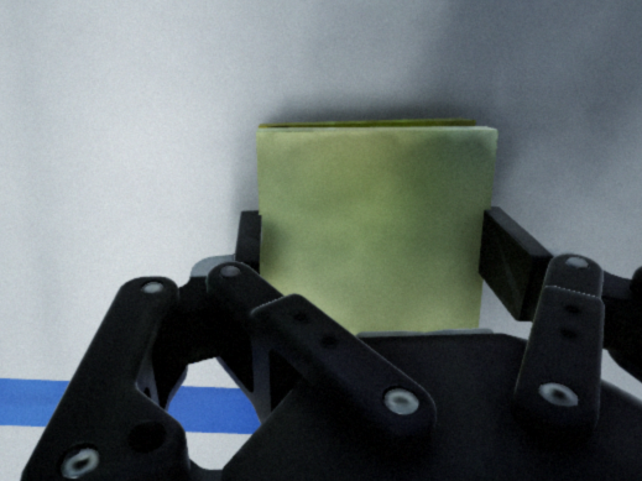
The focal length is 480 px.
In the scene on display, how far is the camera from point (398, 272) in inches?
6.56

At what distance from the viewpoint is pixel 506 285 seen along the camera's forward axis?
5.90 inches

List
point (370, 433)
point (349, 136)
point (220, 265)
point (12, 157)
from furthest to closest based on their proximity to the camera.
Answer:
point (12, 157) → point (349, 136) → point (220, 265) → point (370, 433)

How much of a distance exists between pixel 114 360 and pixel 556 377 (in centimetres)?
7.9

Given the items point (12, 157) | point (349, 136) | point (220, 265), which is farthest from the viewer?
point (12, 157)

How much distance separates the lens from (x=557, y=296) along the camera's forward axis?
0.106 m

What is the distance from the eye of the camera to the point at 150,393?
0.098 meters

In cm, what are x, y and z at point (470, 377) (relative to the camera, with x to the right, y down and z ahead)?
(2.8, 2.6, 9.3)

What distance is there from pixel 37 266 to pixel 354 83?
142 millimetres

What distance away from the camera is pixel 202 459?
21.9cm

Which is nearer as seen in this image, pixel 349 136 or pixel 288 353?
pixel 288 353

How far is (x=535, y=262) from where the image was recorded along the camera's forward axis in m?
0.135

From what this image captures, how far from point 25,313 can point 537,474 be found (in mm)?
191

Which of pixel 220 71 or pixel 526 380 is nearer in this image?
pixel 526 380

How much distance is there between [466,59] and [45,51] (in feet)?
0.496

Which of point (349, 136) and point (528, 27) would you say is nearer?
point (349, 136)

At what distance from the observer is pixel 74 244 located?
184 mm

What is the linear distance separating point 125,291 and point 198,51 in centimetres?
9.8

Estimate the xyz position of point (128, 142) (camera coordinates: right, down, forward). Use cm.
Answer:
(-7.2, -3.6, 17.5)

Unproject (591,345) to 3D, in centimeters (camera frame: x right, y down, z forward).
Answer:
(5.0, 1.9, 9.2)

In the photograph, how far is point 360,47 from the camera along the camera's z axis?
17.3 centimetres

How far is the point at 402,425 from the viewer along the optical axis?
0.244 ft

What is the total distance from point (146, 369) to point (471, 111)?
147 millimetres
